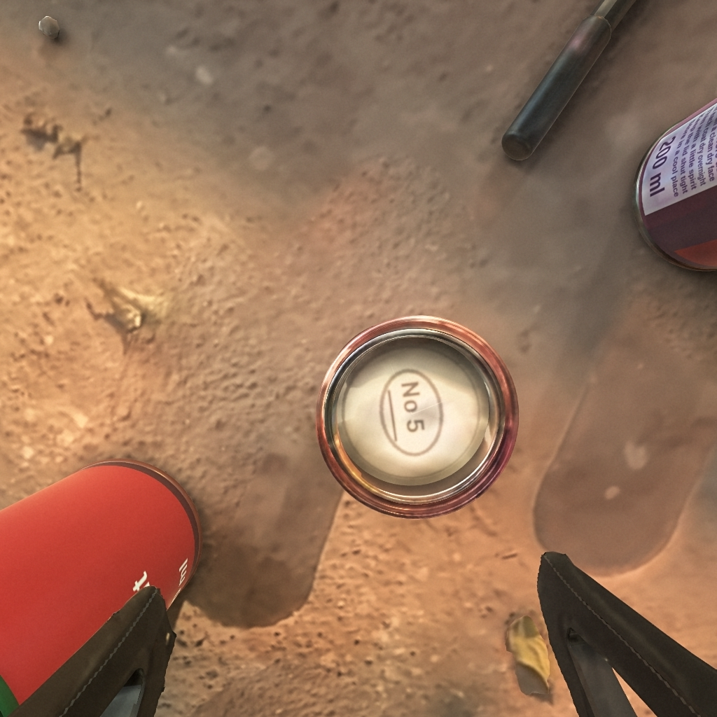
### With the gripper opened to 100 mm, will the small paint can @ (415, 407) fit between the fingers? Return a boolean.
True

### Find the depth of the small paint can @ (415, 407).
160 mm.

